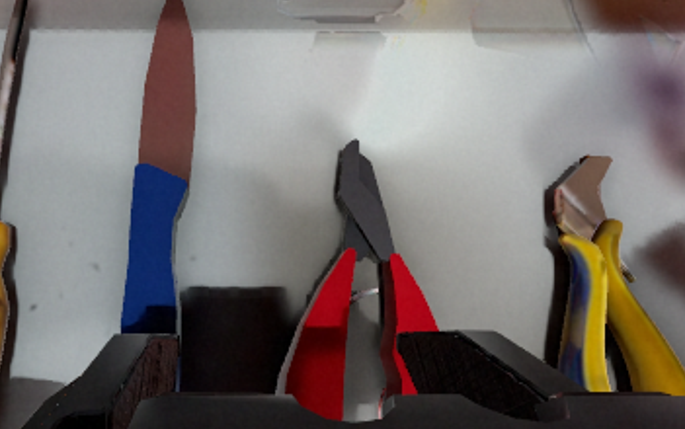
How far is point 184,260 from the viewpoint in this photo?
5.58 inches

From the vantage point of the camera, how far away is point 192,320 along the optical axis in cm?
13.7

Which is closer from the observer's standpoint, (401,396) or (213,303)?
(401,396)

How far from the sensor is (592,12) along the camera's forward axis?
214mm

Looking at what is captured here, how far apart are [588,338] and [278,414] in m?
0.159

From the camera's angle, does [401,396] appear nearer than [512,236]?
Yes

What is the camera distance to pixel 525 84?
19.6cm

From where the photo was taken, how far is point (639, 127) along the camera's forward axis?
0.202 metres

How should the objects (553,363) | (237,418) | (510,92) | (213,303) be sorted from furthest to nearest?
(510,92) > (553,363) > (213,303) > (237,418)

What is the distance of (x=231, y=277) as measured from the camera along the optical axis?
0.475 feet

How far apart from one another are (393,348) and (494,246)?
0.061 m

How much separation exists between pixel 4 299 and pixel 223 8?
148 millimetres

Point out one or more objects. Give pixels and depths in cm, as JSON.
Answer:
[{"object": "red handled pliers", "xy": [317, 363], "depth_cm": 12.9}]

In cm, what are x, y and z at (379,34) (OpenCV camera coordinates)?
(1.1, -7.8, 18.7)

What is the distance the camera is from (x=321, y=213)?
16.0 centimetres

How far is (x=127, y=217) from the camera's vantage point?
140mm

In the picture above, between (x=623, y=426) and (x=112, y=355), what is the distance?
62mm

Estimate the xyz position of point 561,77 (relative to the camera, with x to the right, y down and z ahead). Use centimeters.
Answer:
(8.5, -5.7, 20.1)
